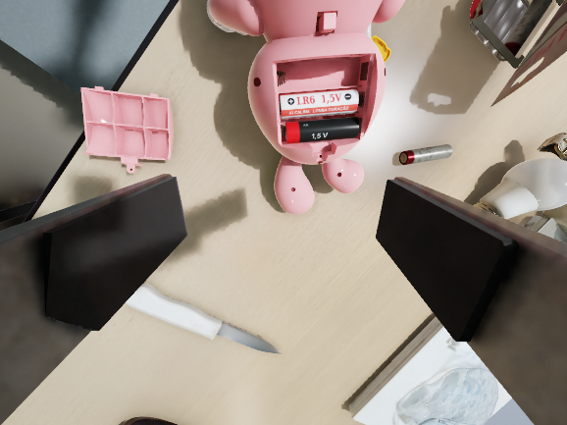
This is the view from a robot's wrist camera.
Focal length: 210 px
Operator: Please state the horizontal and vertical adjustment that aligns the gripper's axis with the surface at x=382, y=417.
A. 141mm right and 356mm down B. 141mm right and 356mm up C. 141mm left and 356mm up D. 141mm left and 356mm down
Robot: A
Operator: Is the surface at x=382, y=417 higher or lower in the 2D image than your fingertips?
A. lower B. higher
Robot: A
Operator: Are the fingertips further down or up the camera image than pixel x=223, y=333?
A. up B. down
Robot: A
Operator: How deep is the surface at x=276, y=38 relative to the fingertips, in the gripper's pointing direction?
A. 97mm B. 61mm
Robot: B
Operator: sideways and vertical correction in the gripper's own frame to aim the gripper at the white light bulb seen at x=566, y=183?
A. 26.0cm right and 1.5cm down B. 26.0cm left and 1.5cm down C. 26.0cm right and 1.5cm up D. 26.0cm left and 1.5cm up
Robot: A
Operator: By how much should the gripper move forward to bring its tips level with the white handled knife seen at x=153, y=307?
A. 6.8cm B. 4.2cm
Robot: A
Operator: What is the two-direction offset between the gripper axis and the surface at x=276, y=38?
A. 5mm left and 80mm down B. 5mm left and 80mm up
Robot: B
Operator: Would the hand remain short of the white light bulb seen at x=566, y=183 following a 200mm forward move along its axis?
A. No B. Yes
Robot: A
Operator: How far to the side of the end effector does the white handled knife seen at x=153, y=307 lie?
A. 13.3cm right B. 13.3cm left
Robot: B
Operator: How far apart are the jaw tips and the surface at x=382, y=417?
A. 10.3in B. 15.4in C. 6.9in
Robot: B
